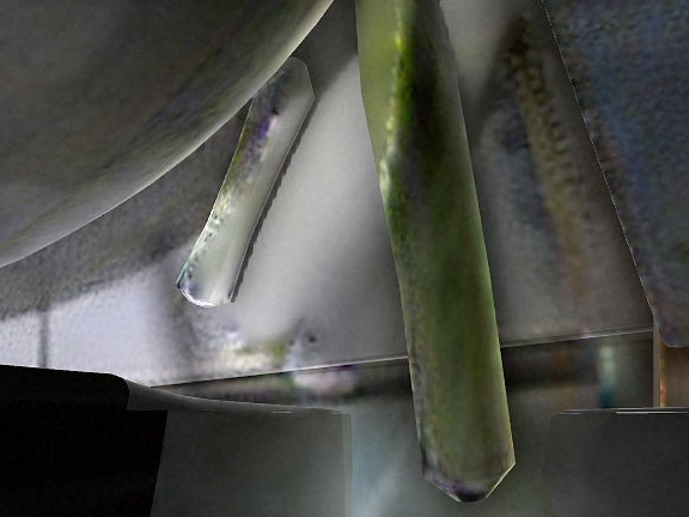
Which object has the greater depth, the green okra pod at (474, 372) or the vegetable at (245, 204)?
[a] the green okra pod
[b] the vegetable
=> [b]
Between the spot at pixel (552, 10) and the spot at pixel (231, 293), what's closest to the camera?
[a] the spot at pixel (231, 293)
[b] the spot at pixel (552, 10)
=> [b]
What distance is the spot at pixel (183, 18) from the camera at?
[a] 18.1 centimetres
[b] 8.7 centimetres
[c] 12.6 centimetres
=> [b]
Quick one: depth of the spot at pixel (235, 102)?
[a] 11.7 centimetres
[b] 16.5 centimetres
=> [a]
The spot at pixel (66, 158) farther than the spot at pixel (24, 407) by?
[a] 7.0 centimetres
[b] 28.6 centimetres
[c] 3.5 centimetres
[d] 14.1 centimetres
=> [a]
